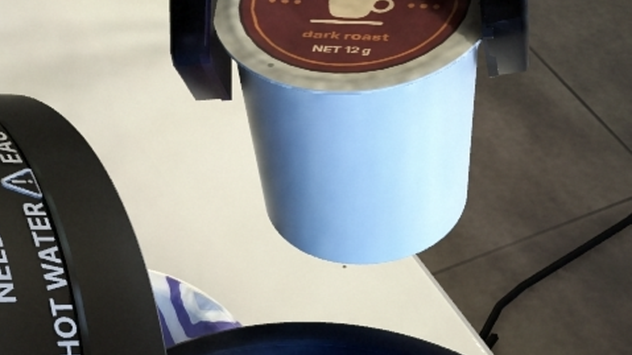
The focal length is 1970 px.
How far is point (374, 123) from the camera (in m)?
0.331
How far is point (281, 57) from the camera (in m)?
0.331
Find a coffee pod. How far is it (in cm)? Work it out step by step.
Position in the image: (399, 93)
Endpoints: (244, 97), (474, 82)
Apparent size = √((474 - 244)² + (97 - 82)²) = 230 px
Actual size ≈ 4.0 cm
Depth = focal length · actual size / apparent size = 1970 · 4.0 / 230 = 34.3 cm
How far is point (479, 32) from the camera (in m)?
0.331
